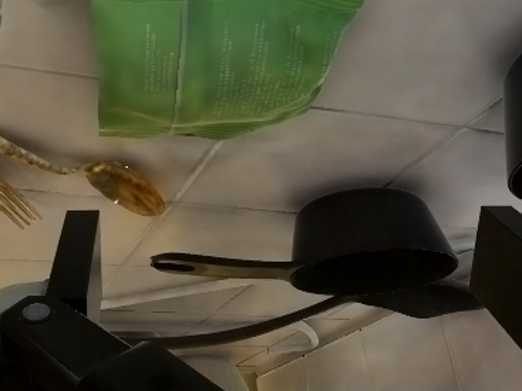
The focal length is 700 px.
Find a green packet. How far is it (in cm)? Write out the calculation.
Pixel: (276, 54)
Edges: (96, 52), (333, 54)
Size in pixels = √((333 − 96)² + (54 − 52)²) = 237 px
Actual size ≈ 8.2 cm
Depth = focal length × actual size / size in pixels = 700 × 8.2 / 237 = 24.2 cm
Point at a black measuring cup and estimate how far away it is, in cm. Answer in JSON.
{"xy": [369, 238], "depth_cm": 35.9}
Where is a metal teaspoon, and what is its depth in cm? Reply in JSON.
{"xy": [115, 175], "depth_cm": 35.2}
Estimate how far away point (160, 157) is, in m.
0.345
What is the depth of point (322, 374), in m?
0.692
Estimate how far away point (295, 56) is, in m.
0.243
